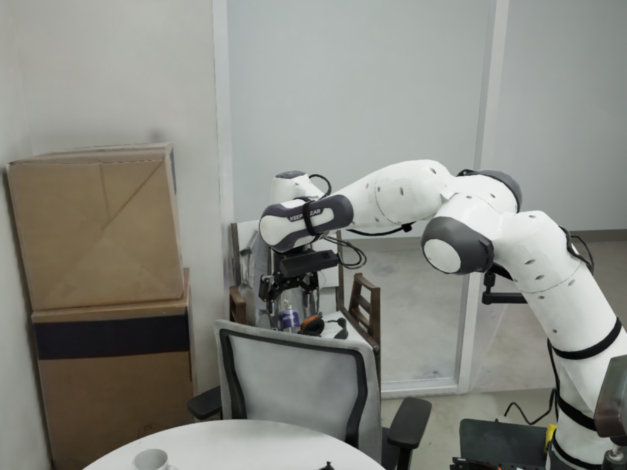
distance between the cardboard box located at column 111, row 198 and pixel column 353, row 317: 1.1 metres
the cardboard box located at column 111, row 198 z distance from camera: 2.2 metres
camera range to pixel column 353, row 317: 2.7 metres
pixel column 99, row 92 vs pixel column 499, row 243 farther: pixel column 99, row 92
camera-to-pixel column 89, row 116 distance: 2.5 metres
